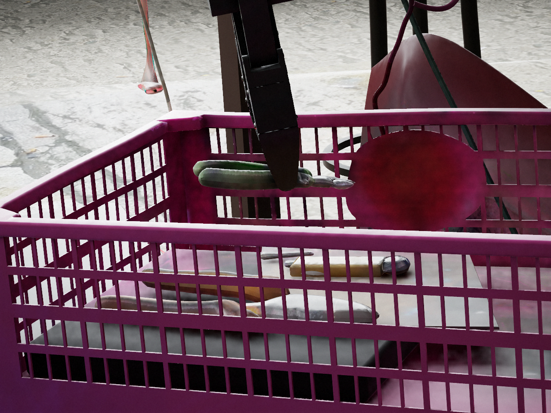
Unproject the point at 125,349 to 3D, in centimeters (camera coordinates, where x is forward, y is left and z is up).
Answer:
(101.6, 9.0, -8.6)

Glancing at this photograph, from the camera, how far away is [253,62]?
3.566ft

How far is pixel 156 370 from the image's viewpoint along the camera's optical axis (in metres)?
1.040

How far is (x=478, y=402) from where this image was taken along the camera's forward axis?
976 mm

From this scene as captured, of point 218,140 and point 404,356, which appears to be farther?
point 218,140

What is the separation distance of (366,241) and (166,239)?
124 mm

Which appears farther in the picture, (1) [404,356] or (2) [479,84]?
(2) [479,84]

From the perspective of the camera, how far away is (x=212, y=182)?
112.3cm

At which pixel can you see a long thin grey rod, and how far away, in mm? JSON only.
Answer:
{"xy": [154, 57], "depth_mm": 2137}

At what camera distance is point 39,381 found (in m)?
1.047

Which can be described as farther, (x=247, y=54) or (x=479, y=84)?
(x=479, y=84)

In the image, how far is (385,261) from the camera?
1.118 meters

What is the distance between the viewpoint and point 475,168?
118.8cm

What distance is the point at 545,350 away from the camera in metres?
1.040

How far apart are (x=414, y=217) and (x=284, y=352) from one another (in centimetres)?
23.0

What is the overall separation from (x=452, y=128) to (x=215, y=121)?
25.9 cm

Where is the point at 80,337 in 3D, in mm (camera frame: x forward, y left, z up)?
(1080, 124, -84)

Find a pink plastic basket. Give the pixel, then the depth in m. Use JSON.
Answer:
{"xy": [403, 184], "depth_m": 1.212}

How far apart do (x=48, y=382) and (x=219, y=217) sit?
0.896 feet
